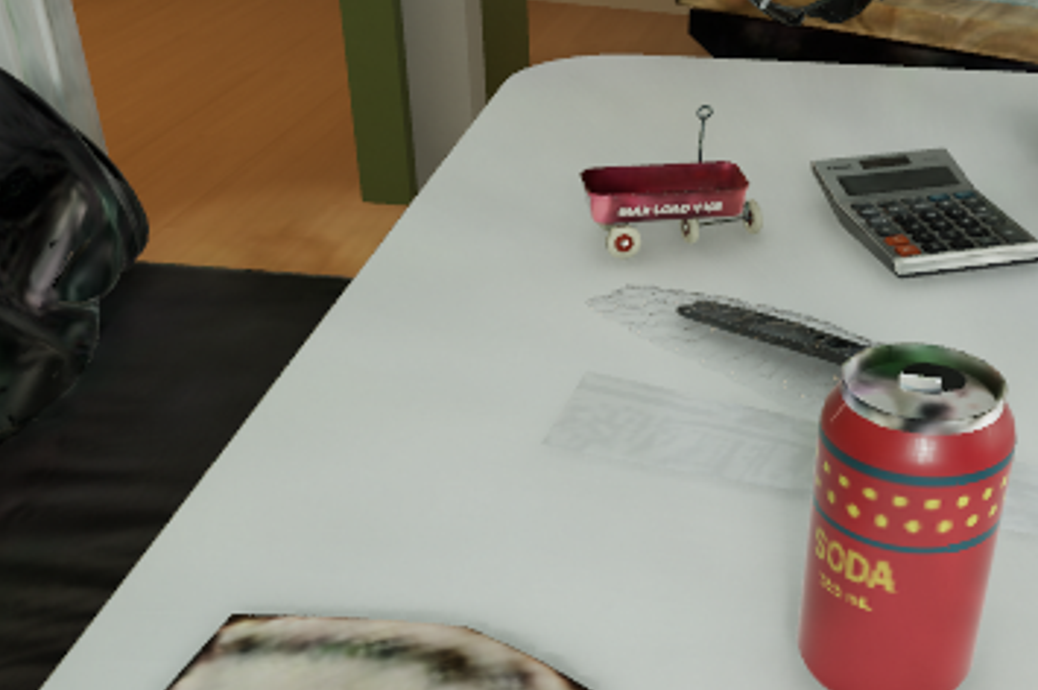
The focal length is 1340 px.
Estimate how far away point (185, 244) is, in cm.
268.0
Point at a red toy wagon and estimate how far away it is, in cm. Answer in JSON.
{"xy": [709, 200], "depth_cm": 81.2}
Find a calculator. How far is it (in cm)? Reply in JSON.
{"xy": [904, 229], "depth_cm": 82.8}
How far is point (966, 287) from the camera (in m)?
0.79
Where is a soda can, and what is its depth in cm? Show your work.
Position in the image: (934, 513)
Opposite edges: (810, 508), (996, 543)
Apparent size = √((996 - 810)² + (543 - 508)²) = 189 px
Actual size ≈ 6.3 cm
Depth = focal length · actual size / apparent size = 1340 · 6.3 / 189 = 44.7 cm
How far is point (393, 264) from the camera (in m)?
0.82
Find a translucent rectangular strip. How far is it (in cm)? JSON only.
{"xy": [630, 434], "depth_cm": 64.6}
